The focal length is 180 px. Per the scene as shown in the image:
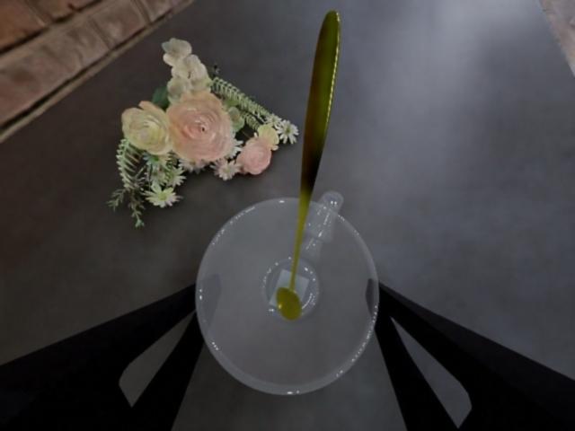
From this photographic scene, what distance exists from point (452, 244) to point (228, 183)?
25.4 cm

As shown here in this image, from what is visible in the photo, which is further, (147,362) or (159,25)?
(159,25)

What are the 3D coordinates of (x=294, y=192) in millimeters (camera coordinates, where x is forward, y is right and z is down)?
(215, 8, -28)

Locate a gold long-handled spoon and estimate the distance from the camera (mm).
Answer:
[324, 71], 60 mm

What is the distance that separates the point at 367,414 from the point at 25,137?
22.17 inches

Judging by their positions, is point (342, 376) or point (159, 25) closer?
point (342, 376)

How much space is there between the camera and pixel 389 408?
0.13 meters

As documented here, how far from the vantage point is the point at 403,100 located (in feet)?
0.90

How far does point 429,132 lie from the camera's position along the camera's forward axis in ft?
0.80

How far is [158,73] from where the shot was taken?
0.34m

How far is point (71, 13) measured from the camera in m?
0.31

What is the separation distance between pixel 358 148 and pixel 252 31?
394mm

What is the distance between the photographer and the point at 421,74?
300 mm

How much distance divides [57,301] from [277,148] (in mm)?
280

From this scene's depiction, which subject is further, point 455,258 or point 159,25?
point 159,25

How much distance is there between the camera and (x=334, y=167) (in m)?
0.23

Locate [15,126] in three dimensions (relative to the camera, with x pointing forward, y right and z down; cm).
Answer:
(29.0, -44.2, -14.5)

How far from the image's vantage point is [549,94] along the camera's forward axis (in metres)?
0.27
